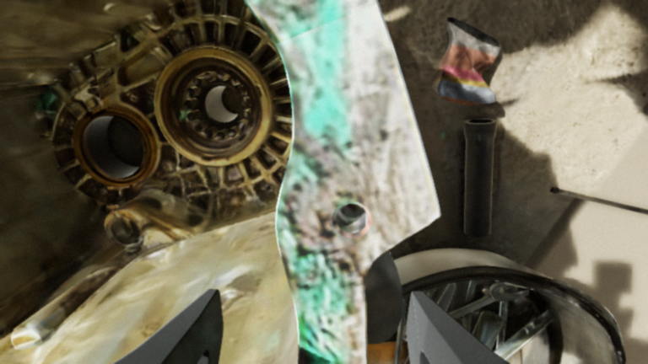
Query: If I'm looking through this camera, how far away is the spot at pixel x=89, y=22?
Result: 360 millimetres
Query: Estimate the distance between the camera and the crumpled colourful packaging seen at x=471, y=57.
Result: 469 millimetres
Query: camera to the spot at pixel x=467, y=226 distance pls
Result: 532 millimetres
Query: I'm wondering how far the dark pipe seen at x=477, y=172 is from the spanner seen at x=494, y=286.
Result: 129 millimetres
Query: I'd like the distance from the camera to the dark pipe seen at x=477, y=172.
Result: 505 millimetres
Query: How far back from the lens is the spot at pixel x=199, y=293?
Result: 291 millimetres
